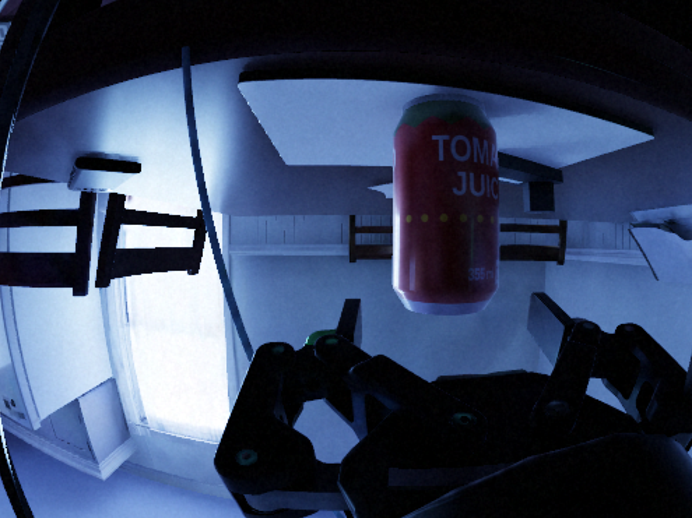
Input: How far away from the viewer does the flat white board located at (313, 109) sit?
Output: approximately 19.6cm
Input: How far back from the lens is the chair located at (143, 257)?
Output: approximately 78.7cm
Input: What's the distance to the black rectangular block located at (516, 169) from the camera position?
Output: approximately 27.8cm
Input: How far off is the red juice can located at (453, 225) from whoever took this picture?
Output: approximately 16.2cm
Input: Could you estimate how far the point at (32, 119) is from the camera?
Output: approximately 15.4cm
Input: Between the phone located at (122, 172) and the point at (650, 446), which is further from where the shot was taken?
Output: the phone located at (122, 172)
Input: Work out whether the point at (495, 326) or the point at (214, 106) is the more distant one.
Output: the point at (495, 326)
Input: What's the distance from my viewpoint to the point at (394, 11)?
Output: approximately 12.5cm
